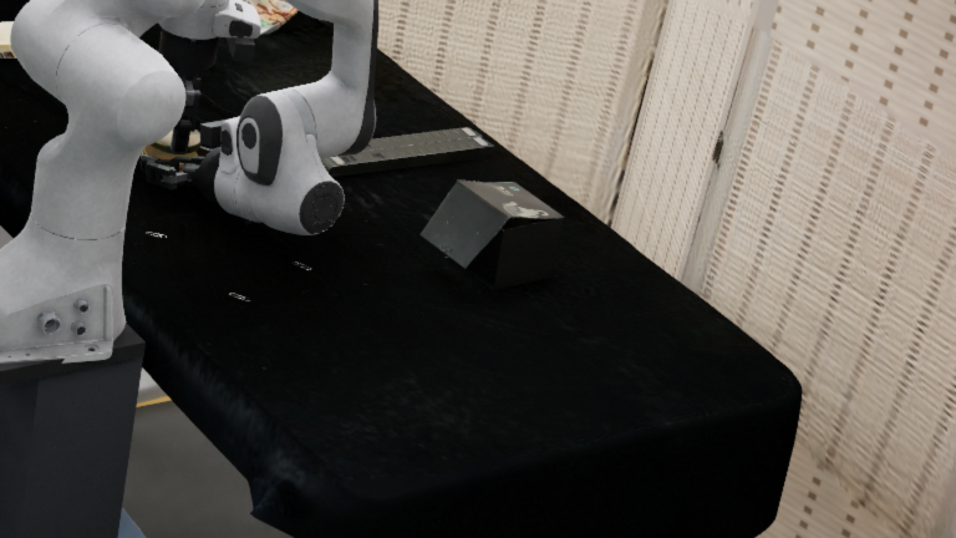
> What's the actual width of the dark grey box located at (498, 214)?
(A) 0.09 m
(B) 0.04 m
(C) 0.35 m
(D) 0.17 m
(D)
